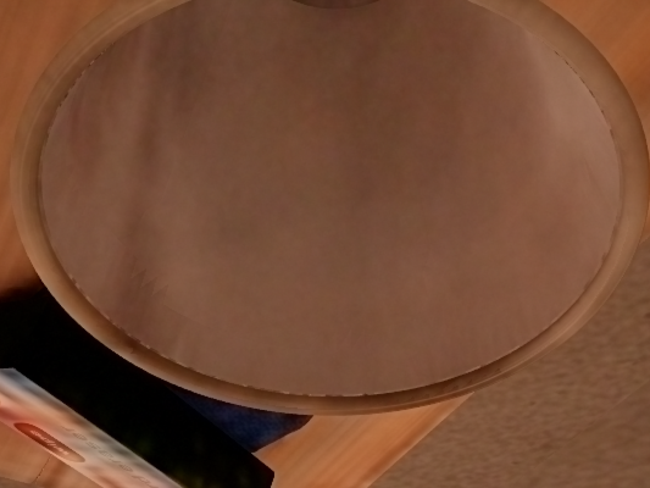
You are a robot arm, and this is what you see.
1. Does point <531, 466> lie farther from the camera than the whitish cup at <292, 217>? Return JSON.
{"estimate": true}
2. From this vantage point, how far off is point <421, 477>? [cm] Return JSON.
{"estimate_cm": 130.6}
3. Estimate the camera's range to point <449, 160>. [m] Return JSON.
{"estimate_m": 0.216}
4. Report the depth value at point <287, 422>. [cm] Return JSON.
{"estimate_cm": 38.9}
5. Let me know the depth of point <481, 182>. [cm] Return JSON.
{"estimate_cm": 20.5}
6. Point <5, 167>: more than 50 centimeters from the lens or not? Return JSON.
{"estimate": false}
